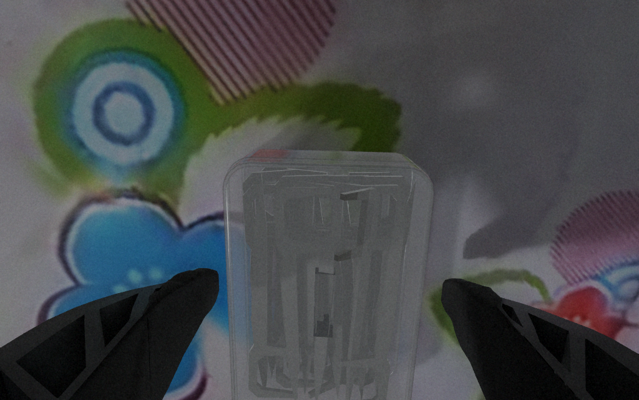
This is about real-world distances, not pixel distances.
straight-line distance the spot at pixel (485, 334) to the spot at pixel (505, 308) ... 9 mm
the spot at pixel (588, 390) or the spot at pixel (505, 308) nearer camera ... the spot at pixel (588, 390)
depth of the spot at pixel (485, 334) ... 93 mm
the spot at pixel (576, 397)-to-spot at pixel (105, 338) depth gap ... 24 mm
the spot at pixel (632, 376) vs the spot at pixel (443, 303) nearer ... the spot at pixel (632, 376)
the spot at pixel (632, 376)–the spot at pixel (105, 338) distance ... 102 mm
